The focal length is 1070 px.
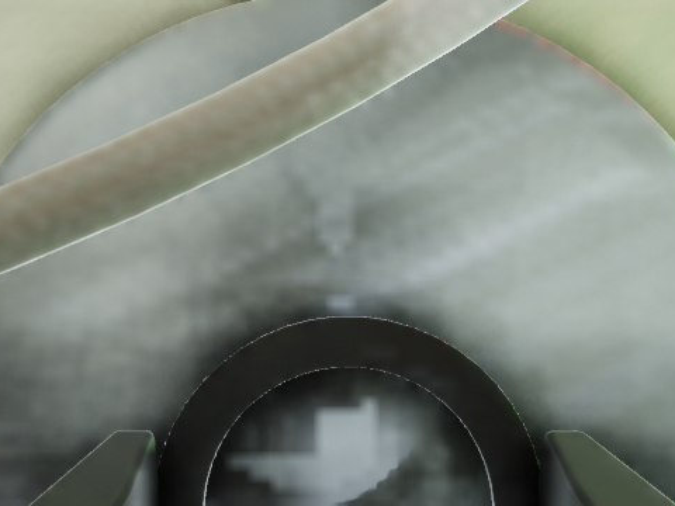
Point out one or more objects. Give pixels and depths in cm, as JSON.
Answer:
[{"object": "grey cable", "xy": [364, 56], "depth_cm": 8.0}, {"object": "black ring gasket", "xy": [207, 436], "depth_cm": 11.9}]

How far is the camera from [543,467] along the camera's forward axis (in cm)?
11.7

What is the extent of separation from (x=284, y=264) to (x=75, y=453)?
0.04 meters

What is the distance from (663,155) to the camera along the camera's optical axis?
140 mm

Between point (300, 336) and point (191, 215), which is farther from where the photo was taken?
point (191, 215)

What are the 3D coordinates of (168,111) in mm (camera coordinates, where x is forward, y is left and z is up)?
(140, 22, 19)

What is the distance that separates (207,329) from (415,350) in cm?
3.3

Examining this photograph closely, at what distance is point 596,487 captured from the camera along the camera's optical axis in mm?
102

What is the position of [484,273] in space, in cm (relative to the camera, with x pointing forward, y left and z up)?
(14.0, -1.9, -0.3)

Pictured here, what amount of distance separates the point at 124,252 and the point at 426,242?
40 mm

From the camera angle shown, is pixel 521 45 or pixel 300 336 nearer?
pixel 300 336

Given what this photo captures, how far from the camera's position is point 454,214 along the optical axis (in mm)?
140

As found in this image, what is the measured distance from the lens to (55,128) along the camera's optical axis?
0.14m

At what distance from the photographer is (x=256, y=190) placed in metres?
0.14

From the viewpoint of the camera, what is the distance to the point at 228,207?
14.0cm

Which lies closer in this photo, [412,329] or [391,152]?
[412,329]

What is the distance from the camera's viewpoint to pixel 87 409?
13.9 cm
